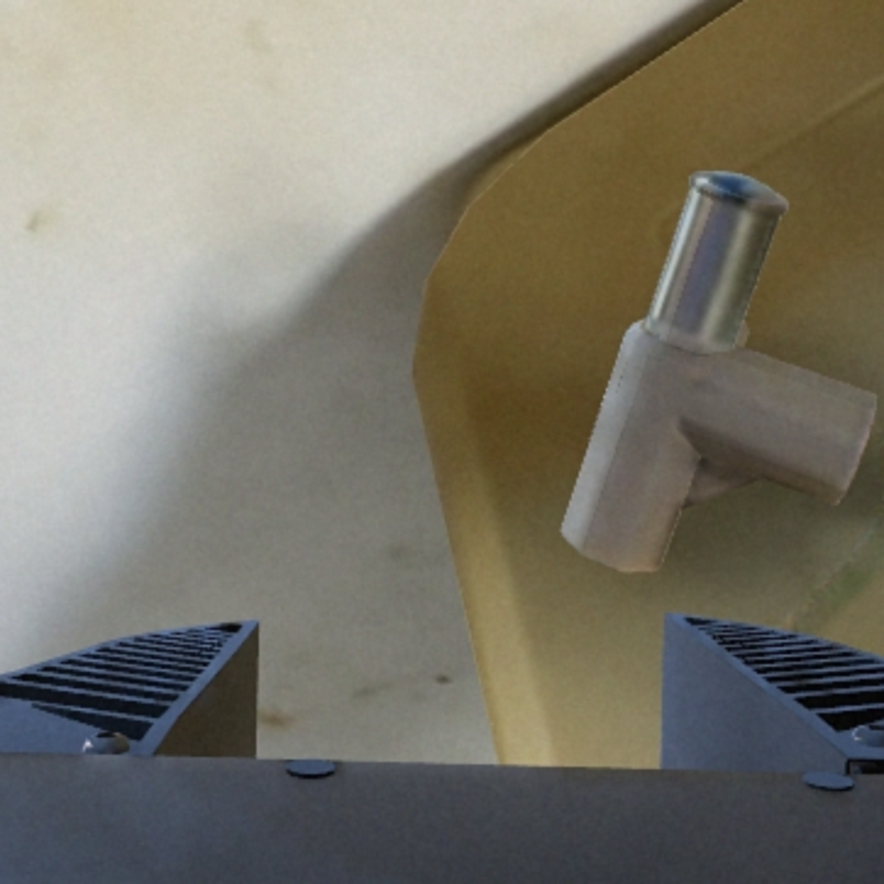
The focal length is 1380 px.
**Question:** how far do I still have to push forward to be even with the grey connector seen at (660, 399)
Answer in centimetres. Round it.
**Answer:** About 14 cm.

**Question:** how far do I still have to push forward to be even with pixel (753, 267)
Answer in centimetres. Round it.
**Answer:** About 13 cm.

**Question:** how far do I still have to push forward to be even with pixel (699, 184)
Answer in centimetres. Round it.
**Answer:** About 13 cm.

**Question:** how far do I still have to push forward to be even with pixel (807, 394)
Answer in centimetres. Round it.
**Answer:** About 13 cm.

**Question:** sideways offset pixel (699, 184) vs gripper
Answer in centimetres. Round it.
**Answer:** Right: 6 cm.

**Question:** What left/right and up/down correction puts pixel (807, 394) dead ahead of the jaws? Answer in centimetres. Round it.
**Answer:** Right: 8 cm; up: 4 cm.

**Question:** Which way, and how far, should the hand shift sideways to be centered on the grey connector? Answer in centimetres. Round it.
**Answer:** Right: 5 cm.

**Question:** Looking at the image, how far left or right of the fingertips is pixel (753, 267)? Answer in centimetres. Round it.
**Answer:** Right: 7 cm.

